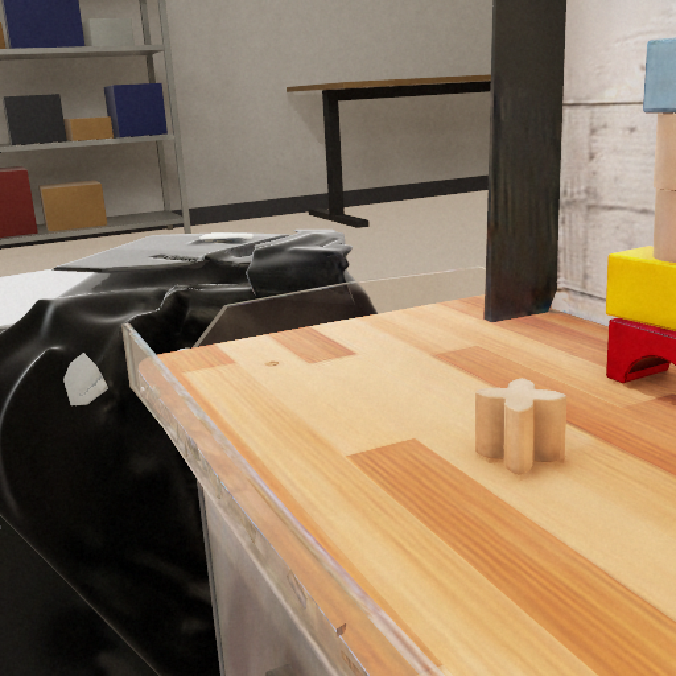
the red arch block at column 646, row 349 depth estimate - 342 mm
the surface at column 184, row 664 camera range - 654 mm
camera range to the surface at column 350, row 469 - 293 mm
